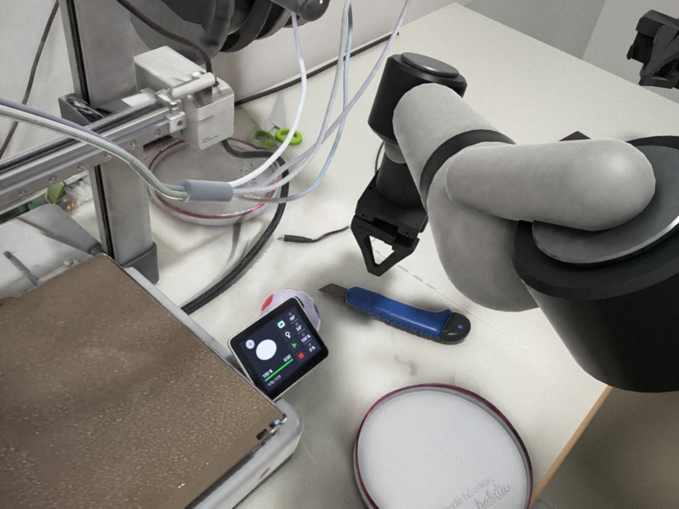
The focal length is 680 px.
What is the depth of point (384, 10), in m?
1.269
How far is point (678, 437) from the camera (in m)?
1.636
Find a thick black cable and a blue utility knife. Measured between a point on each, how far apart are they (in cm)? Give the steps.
Thick black cable: at (235, 270), depth ≈ 79.0 cm
Blue utility knife: at (412, 321), depth ≈ 77.3 cm
Gap in the image plane ≈ 21.2 cm
Depth gap = 79.0 - 77.3 = 1.7 cm
Distance = sqrt(gap in the image plane^2 + depth gap^2) = sqrt(21.2^2 + 1.7^2) = 21.3 cm
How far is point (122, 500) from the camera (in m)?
0.521
